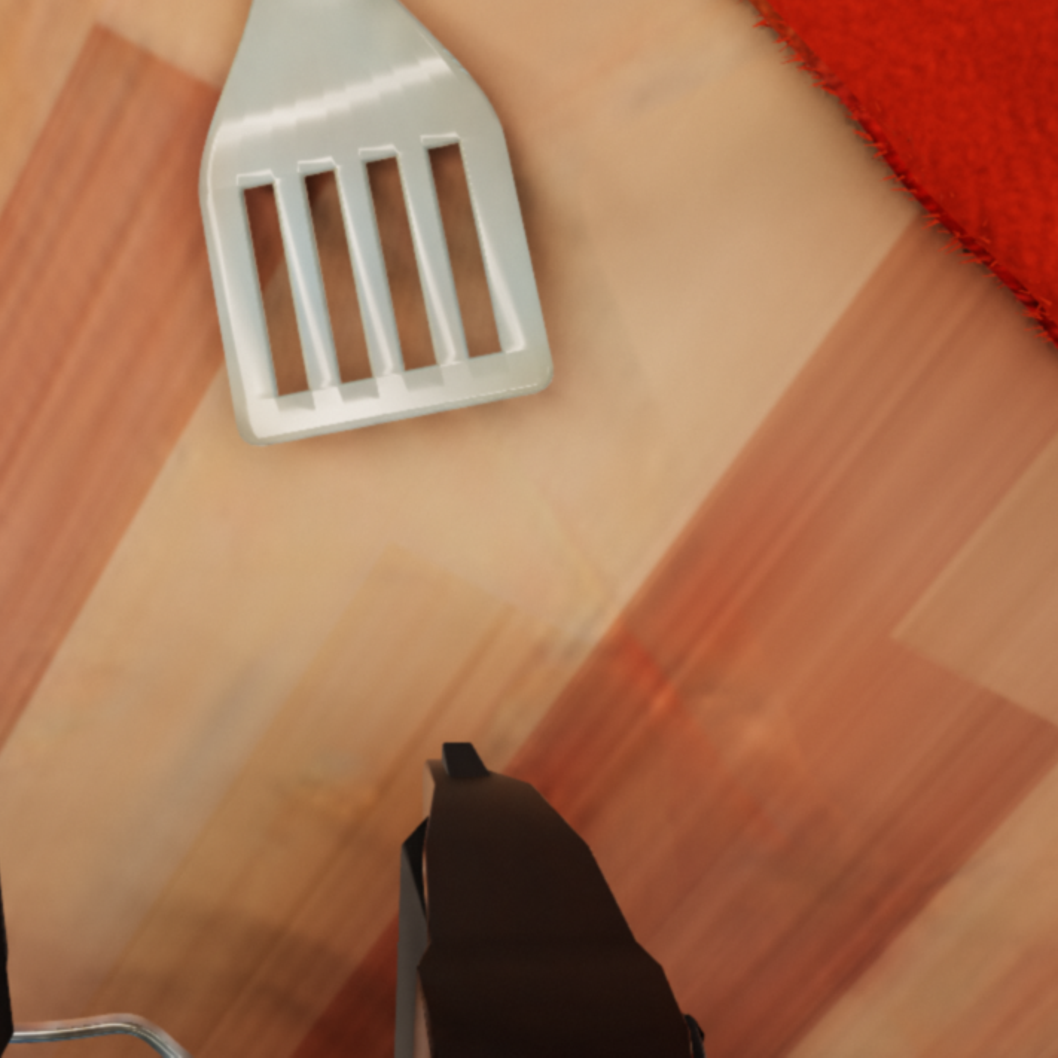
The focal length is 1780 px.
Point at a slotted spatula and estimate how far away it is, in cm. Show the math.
Pixel: (311, 66)
Endpoints: (199, 192), (502, 133)
Apparent span = sqrt((502 - 199)**2 + (192 - 133)**2) = 309 px
Real span ~ 3.3 cm
Depth = focal length * real span / apparent span = 1780 * 3.3 / 309 = 19.0 cm
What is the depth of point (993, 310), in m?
0.199
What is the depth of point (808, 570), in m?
0.215
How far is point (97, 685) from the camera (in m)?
0.228
